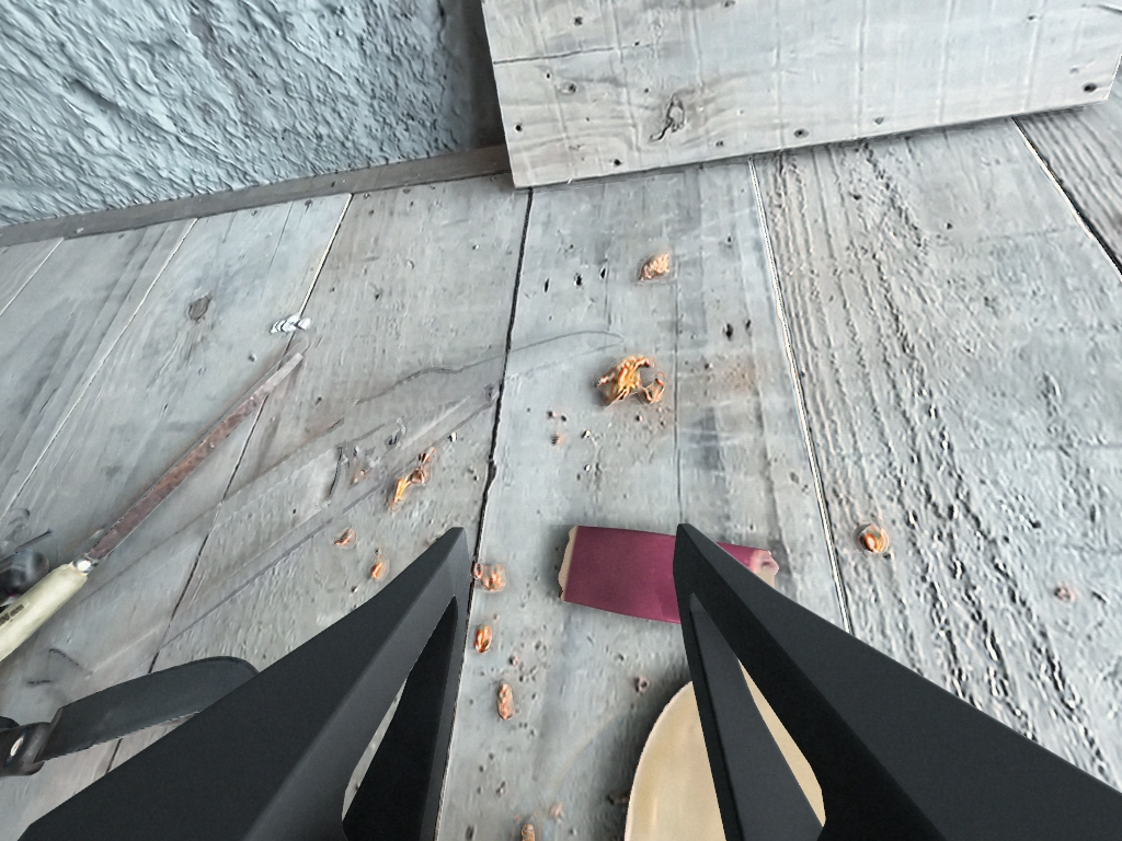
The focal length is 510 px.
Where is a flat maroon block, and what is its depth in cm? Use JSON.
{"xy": [594, 582], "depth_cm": 27.7}
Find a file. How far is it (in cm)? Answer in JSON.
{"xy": [16, 619], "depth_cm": 33.0}
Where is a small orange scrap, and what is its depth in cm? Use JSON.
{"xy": [629, 366], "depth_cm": 35.2}
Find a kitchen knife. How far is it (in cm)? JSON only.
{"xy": [112, 714], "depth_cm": 19.9}
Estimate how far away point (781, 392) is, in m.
0.327
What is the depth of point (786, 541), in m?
0.279
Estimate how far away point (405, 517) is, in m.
0.333
